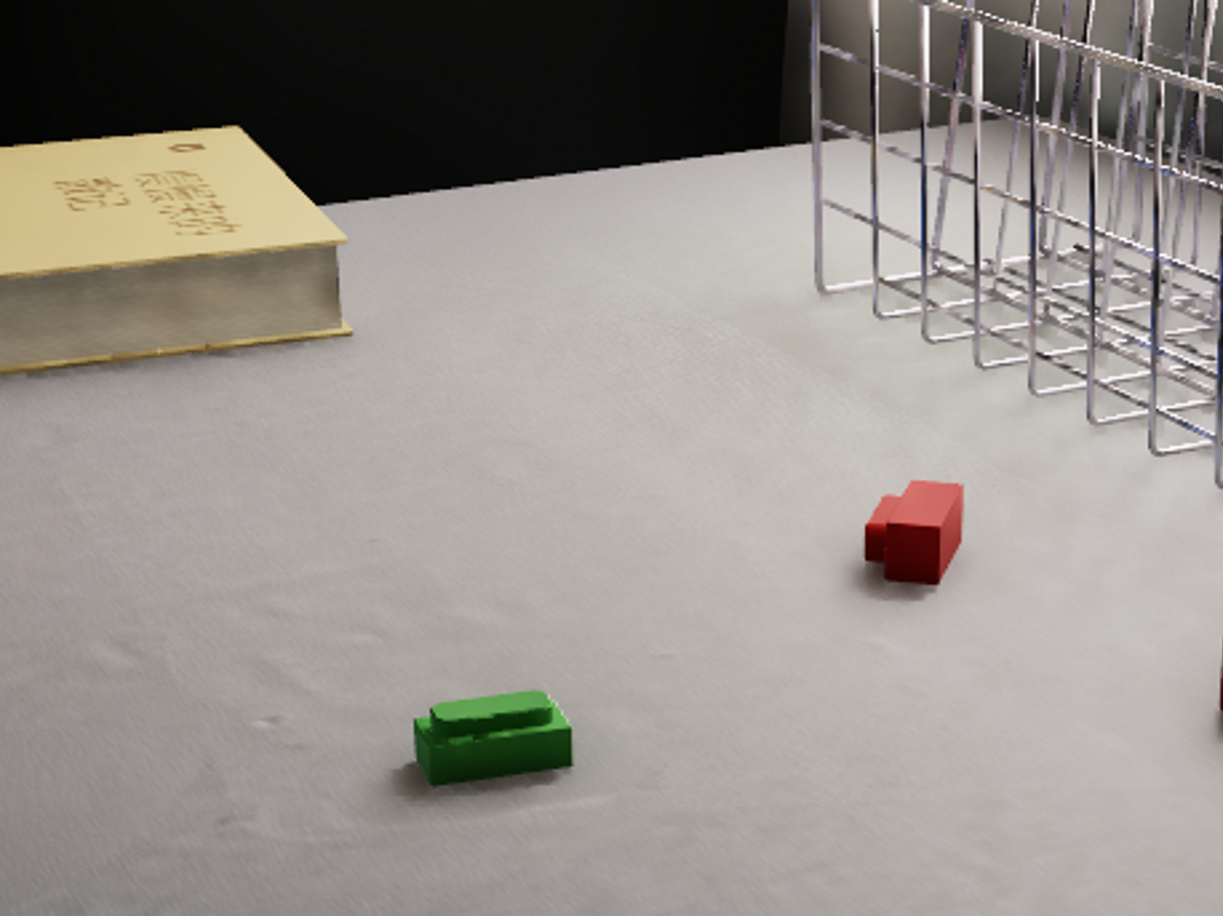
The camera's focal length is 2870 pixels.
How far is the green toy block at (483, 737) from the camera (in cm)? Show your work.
Actual size: about 3.2 cm
Edges: (414, 748), (571, 725)
Apparent size = sqrt((571 - 414)^2 + (748 - 725)^2) = 159 px
Distance = focal length * actual size / apparent size = 2870 * 3.2 / 159 = 57.8 cm
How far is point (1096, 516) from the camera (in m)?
0.716
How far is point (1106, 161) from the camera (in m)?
1.057
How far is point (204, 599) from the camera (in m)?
0.674
